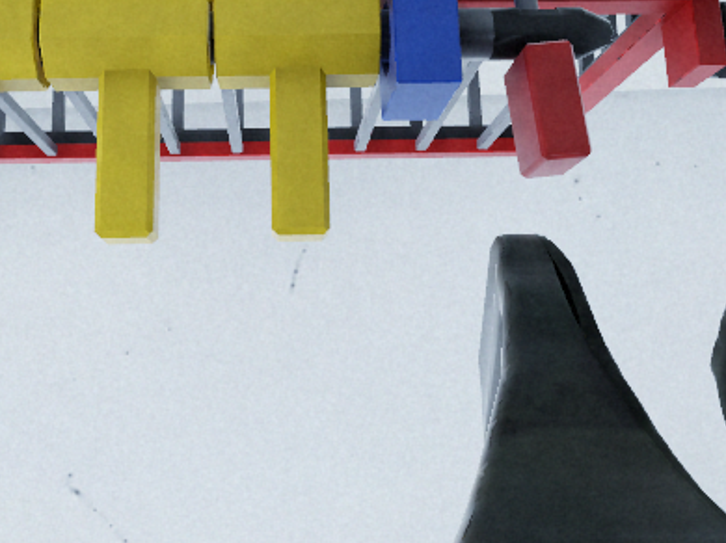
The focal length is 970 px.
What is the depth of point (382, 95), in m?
0.164
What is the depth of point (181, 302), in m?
0.486
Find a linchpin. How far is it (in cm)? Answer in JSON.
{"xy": [535, 95], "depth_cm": 14.9}
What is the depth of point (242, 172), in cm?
50.1
